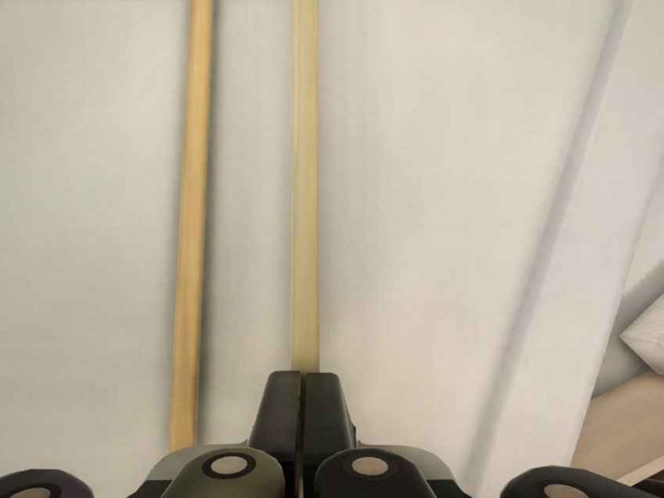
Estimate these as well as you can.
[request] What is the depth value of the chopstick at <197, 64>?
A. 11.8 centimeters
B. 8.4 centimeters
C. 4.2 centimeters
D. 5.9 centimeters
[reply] A
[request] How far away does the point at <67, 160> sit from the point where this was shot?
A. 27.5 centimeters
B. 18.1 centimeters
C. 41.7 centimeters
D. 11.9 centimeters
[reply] D
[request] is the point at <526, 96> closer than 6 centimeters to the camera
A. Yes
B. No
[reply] B
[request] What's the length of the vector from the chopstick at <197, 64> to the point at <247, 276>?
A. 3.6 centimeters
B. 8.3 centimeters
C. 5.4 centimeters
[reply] C
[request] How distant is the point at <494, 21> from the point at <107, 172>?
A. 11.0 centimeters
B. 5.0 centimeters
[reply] A
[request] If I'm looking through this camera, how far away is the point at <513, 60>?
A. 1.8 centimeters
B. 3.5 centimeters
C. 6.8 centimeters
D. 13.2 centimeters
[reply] D
